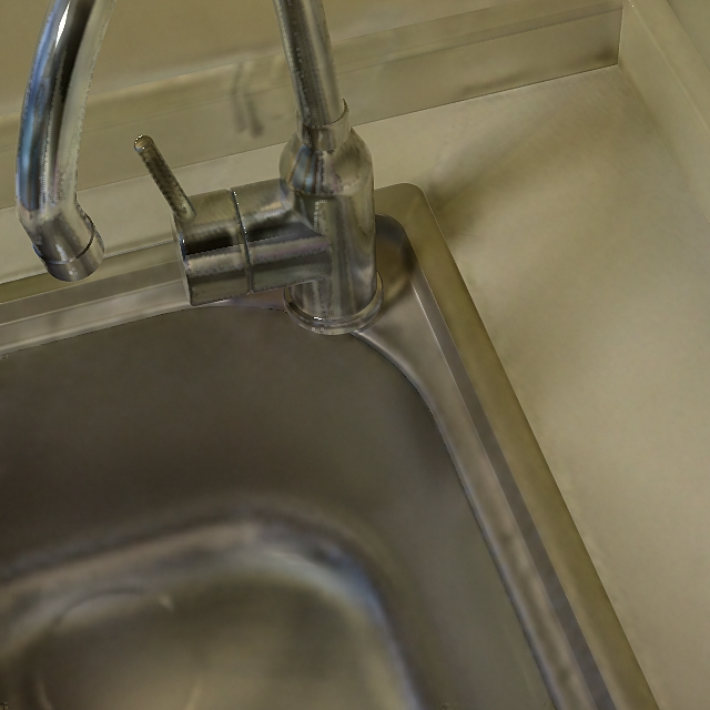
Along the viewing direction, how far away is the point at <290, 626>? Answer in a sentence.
The z-distance from the camera to the point at <290, 626> is 104.0 cm.
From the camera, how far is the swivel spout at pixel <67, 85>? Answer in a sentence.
From the lens, the swivel spout at pixel <67, 85> is about 61.0 cm away.
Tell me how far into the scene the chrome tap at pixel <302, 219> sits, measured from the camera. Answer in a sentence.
From the viewpoint of this photo, the chrome tap at pixel <302, 219> is 87.1 cm away.
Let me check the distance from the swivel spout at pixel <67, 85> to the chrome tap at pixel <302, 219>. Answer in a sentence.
The swivel spout at pixel <67, 85> and the chrome tap at pixel <302, 219> are 27.0 cm apart.
